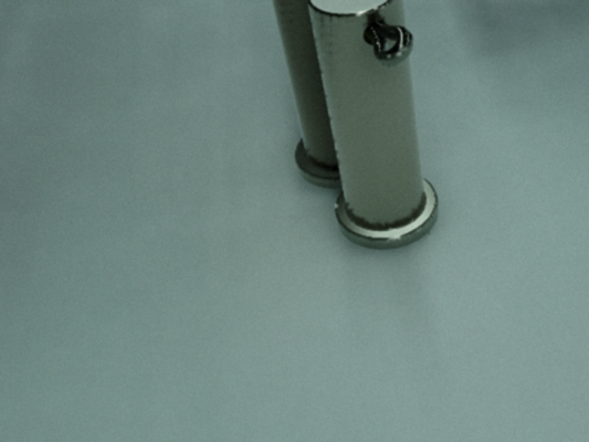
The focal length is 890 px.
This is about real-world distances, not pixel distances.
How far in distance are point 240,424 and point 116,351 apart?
0.131ft

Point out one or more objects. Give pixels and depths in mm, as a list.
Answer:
- large cotter pin (389, 32): 180 mm

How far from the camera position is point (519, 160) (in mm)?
238

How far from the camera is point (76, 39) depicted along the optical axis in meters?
0.329

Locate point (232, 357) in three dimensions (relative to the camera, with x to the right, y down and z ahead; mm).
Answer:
(-14, 32, 207)

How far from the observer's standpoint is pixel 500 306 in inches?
8.03

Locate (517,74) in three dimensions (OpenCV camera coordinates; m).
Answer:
(0.067, -0.044, 0.265)

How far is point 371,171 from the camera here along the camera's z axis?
20.9 centimetres

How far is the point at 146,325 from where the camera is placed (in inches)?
8.65

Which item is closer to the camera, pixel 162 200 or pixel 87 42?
pixel 162 200

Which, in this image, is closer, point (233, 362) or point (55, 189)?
point (233, 362)

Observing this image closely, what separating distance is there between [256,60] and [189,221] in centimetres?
7.7

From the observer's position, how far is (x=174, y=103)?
0.943 ft

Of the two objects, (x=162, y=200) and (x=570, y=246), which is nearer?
(x=570, y=246)

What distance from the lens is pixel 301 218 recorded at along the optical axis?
0.237 meters

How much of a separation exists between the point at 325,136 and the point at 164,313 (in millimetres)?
62

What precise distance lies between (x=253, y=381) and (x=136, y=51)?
15.7 cm

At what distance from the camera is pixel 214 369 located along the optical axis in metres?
0.206
